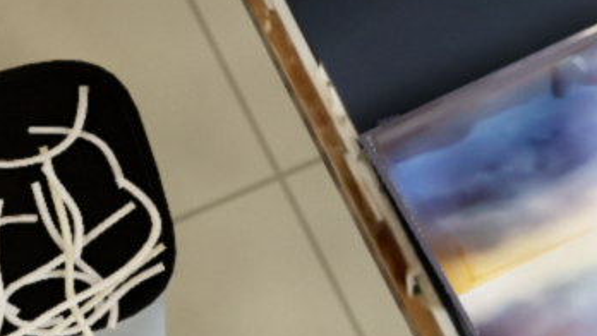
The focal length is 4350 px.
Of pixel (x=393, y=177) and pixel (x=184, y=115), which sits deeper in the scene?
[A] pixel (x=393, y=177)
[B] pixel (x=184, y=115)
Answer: B
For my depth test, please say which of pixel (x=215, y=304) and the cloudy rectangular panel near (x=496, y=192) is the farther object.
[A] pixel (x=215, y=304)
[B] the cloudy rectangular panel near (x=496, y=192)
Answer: A
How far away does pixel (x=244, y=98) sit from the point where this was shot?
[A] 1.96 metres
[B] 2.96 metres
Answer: B
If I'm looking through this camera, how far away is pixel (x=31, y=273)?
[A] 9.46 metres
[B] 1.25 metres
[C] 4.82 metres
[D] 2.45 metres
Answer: D
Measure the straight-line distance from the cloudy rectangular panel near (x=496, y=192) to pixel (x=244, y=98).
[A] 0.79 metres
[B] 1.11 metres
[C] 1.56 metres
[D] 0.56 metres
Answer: A
